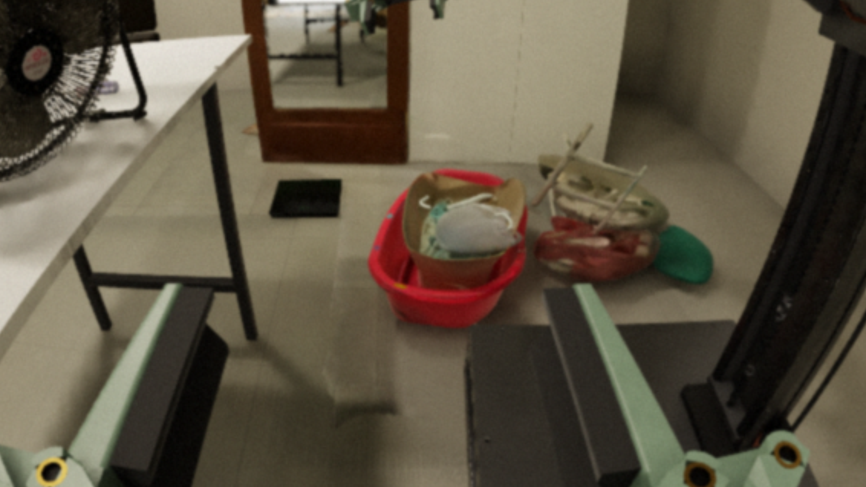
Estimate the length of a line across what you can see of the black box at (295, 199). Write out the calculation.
Actual size ≈ 26.3 cm
Opposite edges: (272, 199), (339, 199)
Size in pixels = 339 − 272 = 67 px
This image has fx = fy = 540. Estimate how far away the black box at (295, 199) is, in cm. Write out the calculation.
Depth = focal length × actual size ÷ size in pixels = 540 × 26.3 ÷ 67 = 212.0 cm
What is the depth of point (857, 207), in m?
0.46
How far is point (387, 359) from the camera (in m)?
1.40
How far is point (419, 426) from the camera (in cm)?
120.2
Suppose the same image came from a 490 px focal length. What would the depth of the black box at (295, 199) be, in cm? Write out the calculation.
Depth = focal length × actual size ÷ size in pixels = 490 × 26.3 ÷ 67 = 192.3 cm
